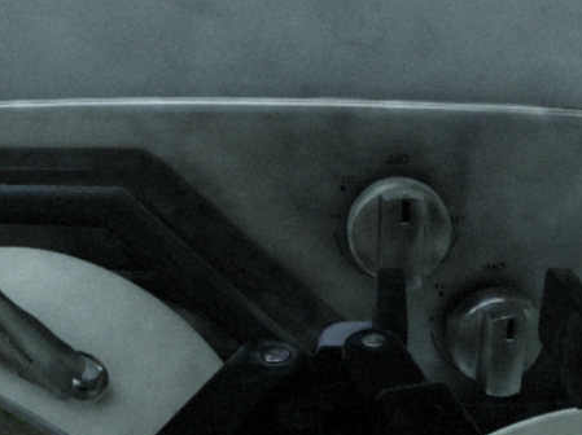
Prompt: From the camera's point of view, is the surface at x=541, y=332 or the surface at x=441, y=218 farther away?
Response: surface at x=441, y=218

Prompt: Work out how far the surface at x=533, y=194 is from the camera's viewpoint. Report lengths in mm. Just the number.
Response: 274

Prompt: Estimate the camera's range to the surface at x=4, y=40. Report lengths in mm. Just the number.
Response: 282

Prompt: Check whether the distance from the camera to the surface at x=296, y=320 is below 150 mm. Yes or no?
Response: No

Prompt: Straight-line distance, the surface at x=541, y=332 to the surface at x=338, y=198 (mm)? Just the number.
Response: 134

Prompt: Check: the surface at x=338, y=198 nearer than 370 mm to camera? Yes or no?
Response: Yes

